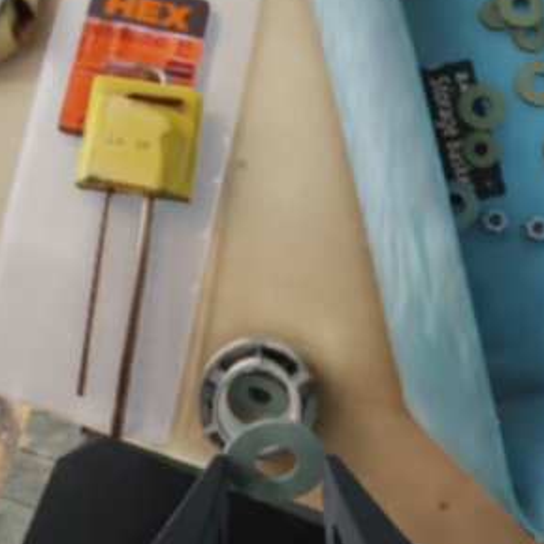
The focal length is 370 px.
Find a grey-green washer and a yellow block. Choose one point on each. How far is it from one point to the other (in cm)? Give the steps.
Grey-green washer: at (471, 206), depth ~ 16.9 cm
Yellow block: at (160, 127), depth ~ 15.4 cm
Gap in the image plane ~ 14.1 cm
Depth gap = 16.9 - 15.4 = 1.5 cm
Total distance = sqrt(gap in the image plane**2 + depth gap**2) = sqrt(14.1**2 + 1.5**2) = 14.2 cm
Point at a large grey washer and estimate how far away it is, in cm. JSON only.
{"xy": [260, 432], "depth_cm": 8.9}
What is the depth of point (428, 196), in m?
0.099
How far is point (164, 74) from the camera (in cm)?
16.8
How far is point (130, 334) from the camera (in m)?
0.153
